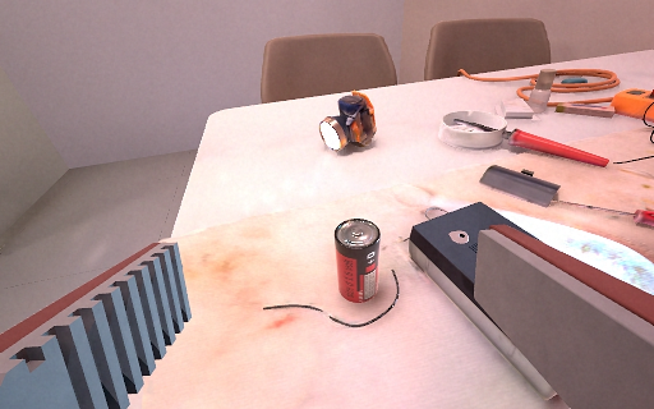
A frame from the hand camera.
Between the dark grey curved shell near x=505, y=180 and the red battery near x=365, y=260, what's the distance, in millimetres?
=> 221 millimetres.
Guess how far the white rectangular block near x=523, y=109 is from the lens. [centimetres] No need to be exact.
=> 48 centimetres.
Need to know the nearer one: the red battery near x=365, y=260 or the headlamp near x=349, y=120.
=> The red battery.
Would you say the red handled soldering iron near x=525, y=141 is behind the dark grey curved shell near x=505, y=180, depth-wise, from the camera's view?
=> Yes.
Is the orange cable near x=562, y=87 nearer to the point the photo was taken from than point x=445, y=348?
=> No.
